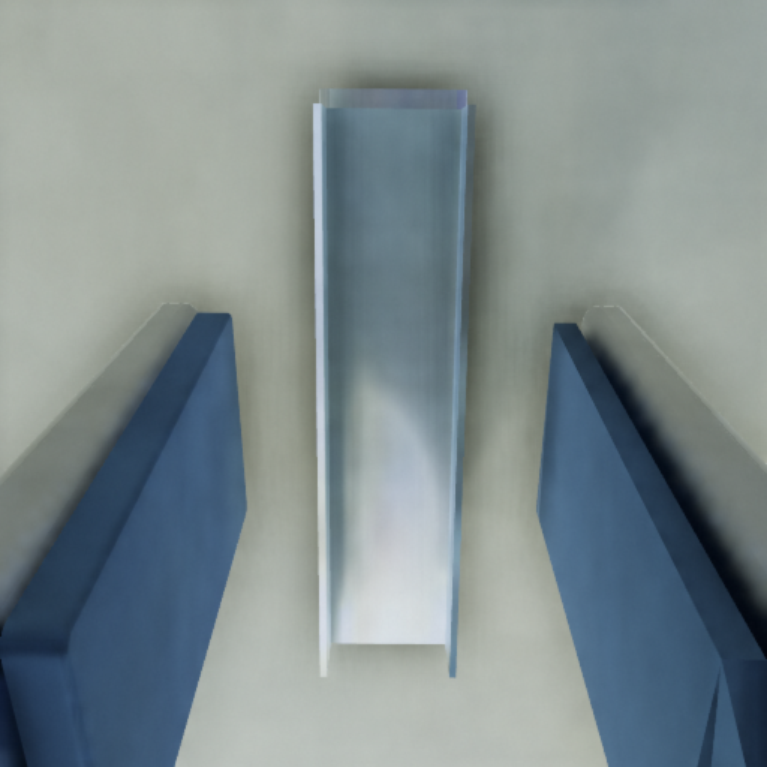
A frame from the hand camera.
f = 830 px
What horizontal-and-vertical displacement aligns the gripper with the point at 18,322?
4.0 cm to the left, 0.5 cm up
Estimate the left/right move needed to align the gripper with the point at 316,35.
0.7 cm to the left
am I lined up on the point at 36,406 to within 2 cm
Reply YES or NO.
NO
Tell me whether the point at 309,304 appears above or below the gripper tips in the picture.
above
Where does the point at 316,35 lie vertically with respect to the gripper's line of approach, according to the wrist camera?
3.3 cm up
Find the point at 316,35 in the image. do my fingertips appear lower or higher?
lower
